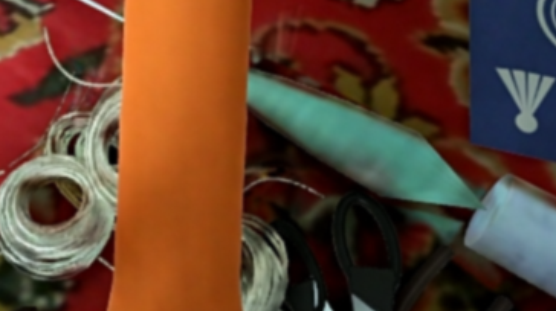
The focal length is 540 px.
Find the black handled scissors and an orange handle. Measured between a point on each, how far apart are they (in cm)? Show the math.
Black handled scissors: at (368, 308), depth ≈ 19.3 cm
Orange handle: at (164, 192), depth ≈ 9.2 cm
Offset in the image plane ≈ 8.2 cm
Depth offset = 19.3 − 9.2 = 10.1 cm
Straight-line distance = √(offset in the image plane² + depth offset²) = √(8.2² + 10.1²) = 13.0 cm
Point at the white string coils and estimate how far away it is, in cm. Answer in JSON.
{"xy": [100, 224], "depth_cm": 19.4}
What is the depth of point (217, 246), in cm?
9.4
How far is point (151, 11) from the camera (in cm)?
9.3
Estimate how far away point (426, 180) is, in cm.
19.8
